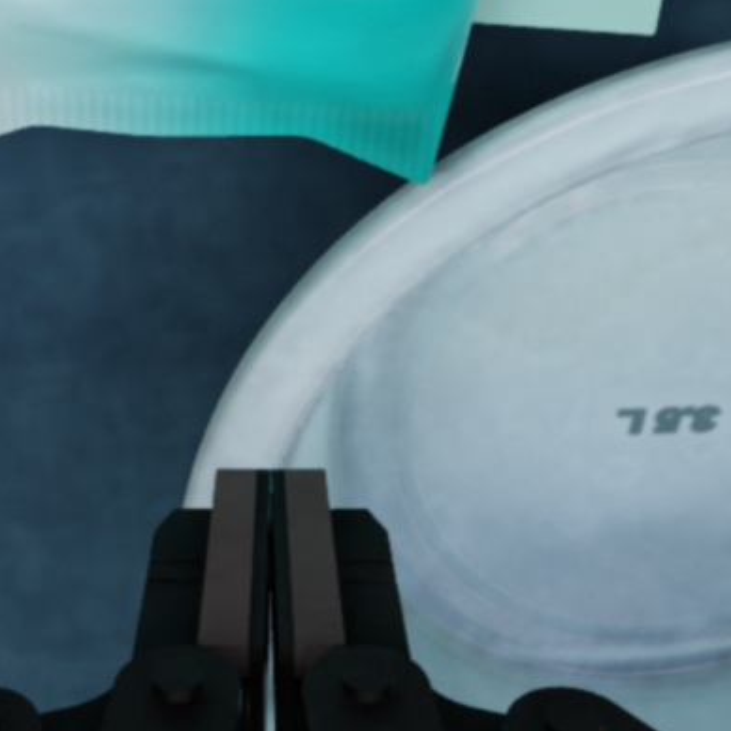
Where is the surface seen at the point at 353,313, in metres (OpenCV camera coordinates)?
(-0.002, -0.010, 0.246)

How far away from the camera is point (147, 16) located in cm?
18.7

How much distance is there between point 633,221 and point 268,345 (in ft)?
0.419

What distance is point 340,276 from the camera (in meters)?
0.243

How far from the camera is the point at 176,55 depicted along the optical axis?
202 mm

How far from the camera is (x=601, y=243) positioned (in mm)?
339

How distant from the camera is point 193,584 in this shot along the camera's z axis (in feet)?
0.465

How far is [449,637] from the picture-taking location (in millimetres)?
394

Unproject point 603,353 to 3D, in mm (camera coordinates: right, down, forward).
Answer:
(64, -3, 354)

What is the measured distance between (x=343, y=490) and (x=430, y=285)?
66 mm

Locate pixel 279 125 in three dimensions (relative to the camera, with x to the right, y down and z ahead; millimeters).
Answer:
(-15, -41, 218)

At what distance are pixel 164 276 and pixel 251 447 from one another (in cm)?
9.6

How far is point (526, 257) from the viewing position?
0.339 m

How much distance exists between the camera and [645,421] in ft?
1.195

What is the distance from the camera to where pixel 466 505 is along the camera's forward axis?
374 millimetres

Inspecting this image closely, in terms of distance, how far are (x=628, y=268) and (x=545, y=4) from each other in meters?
0.130

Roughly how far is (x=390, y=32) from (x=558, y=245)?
0.507ft
